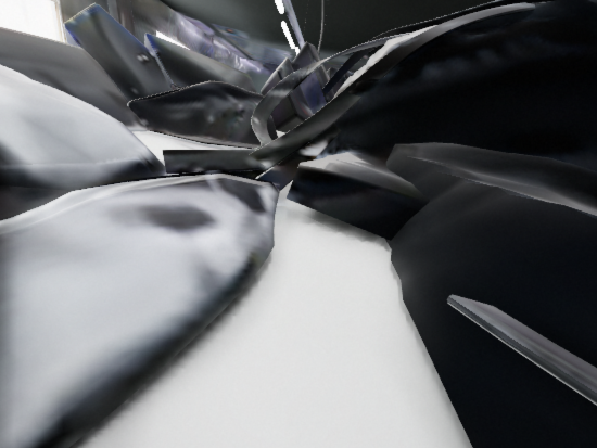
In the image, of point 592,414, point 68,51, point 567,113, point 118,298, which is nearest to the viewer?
point 592,414

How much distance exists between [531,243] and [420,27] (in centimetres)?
37.7

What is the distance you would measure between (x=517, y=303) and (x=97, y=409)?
0.367ft

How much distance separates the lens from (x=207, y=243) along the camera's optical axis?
0.346 feet

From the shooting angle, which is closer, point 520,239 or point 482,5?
point 520,239

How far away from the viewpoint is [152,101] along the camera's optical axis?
48.0cm

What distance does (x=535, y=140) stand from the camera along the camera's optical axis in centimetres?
20.2

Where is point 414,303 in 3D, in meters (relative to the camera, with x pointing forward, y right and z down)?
(0.107, 0.050, 0.034)

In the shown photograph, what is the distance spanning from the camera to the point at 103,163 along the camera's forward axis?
143 mm

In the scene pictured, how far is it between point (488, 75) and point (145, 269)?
0.291 meters

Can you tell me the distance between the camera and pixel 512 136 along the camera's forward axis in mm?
210

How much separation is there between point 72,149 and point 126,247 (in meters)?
0.095

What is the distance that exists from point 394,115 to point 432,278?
0.197 meters

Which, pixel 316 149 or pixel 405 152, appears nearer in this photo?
pixel 405 152

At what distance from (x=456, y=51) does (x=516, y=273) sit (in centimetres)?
24.1

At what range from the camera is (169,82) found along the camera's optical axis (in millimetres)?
586

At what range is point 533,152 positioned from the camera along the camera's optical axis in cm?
20.1

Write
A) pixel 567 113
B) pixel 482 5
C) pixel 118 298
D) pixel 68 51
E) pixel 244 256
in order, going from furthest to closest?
1. pixel 68 51
2. pixel 482 5
3. pixel 567 113
4. pixel 244 256
5. pixel 118 298

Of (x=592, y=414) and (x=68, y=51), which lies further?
(x=68, y=51)

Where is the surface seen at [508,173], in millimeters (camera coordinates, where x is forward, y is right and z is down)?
(184, 157, -38)

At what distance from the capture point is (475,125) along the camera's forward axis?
0.732 ft

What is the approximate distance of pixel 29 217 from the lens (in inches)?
3.76

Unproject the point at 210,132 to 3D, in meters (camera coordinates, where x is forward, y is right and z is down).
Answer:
(0.514, -0.182, -0.189)
